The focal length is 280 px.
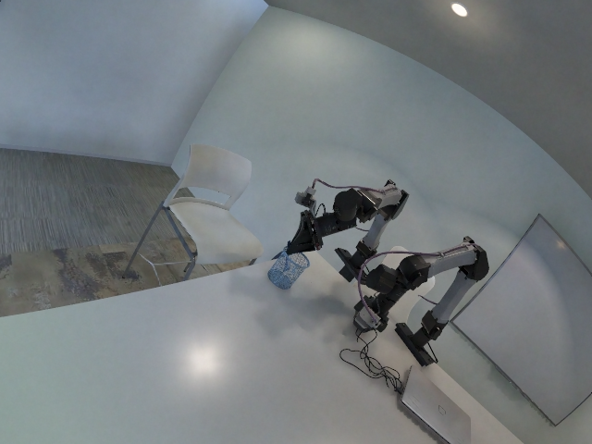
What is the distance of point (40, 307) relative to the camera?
0.999 metres

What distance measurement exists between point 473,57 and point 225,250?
193.7 cm

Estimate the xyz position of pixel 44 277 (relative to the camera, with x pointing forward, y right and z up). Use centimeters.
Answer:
(114.7, -151.8, -33.8)

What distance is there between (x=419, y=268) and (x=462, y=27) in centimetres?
145.2

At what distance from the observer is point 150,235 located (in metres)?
2.148

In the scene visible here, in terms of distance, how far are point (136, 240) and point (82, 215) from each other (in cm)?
51.3

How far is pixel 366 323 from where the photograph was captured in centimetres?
69.0

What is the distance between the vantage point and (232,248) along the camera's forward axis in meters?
1.418

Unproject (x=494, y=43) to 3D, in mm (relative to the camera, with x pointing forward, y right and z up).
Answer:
(1013, 1099, 986)

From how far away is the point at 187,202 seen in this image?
1543 millimetres

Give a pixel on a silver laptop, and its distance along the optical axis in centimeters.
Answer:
[454,427], 56.1 centimeters

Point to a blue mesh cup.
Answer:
[282, 284]

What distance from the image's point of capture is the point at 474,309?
1789 millimetres

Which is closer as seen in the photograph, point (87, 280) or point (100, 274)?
point (87, 280)

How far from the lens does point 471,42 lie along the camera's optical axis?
1.165 meters

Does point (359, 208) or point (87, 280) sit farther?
point (87, 280)

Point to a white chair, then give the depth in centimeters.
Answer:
(209,224), 151.1 centimeters

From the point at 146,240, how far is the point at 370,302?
6.408 feet

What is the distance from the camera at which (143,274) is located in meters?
1.767

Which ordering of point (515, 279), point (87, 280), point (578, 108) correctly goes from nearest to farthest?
point (578, 108) < point (87, 280) < point (515, 279)
